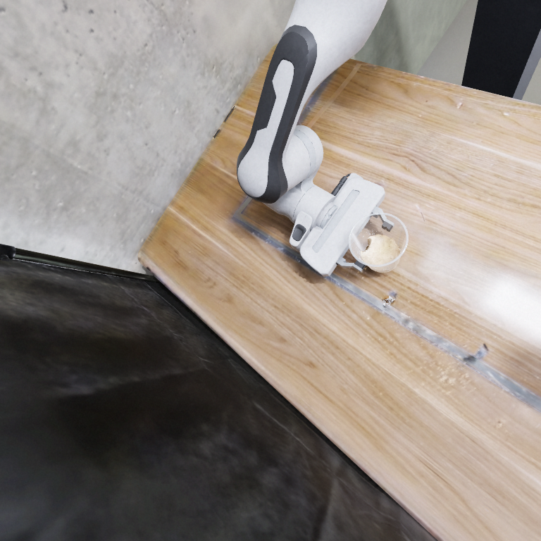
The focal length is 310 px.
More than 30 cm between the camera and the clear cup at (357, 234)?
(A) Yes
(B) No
(A)
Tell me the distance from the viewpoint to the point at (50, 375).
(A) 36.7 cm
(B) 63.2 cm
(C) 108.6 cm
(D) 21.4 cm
(A)
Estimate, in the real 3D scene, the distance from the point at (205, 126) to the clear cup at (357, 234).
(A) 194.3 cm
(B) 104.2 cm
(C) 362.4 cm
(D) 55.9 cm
(D)
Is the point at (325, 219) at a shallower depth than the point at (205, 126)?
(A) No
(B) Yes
(B)
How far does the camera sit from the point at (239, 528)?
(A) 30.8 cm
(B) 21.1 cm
(A)
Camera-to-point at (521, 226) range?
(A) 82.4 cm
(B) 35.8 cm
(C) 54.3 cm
(C)
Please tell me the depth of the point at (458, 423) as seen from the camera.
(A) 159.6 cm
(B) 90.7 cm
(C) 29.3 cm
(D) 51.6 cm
(D)
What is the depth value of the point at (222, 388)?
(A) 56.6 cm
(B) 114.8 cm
(A)
